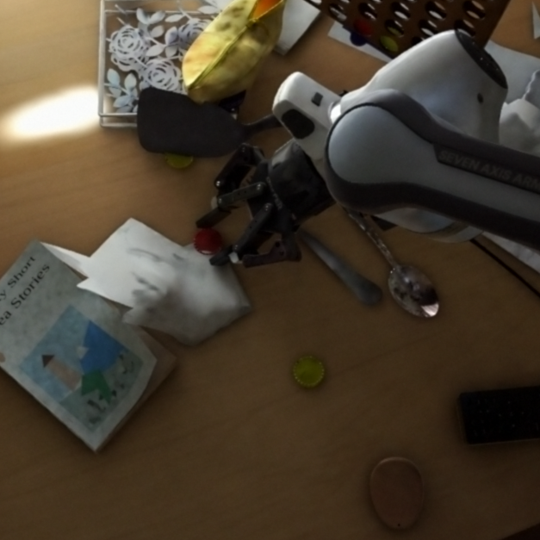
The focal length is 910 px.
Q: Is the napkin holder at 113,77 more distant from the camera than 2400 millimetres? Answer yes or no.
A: No
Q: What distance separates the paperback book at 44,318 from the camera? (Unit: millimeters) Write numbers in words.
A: Nine hundred thirty-seven millimetres
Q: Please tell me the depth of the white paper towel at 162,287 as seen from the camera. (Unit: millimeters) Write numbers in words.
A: Nine hundred twenty-nine millimetres
